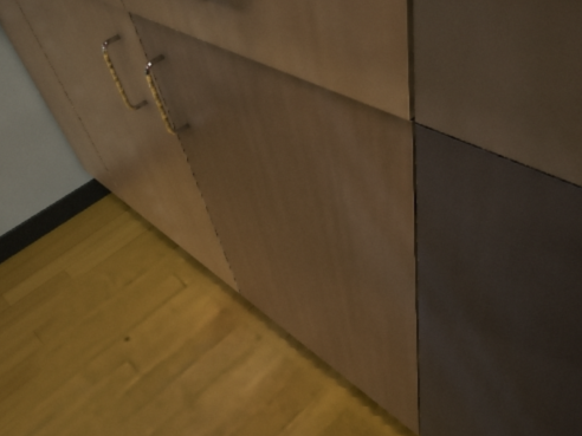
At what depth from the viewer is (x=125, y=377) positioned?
3.548 feet

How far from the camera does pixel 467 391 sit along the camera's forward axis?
0.592 m

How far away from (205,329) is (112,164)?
0.405 metres

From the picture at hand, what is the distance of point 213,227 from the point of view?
920mm

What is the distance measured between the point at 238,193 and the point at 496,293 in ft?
1.301

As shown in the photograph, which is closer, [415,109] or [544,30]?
[544,30]

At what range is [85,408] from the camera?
1048 mm

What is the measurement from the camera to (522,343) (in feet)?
1.525

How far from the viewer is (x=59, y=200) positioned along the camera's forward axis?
4.693 ft

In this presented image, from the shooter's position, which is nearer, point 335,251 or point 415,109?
point 415,109

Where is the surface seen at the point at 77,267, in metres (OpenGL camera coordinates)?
(-0.520, -0.122, -1.332)

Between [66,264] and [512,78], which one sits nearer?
[512,78]

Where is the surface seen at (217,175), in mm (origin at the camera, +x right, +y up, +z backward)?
(-104, 60, -765)

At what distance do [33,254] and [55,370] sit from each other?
388 millimetres

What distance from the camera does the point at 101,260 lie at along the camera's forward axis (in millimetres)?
1336

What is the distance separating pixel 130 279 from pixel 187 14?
33.21 inches

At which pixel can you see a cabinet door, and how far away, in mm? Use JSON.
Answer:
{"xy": [73, 20], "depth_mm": 819}

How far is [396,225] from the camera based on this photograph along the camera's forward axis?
0.503 meters
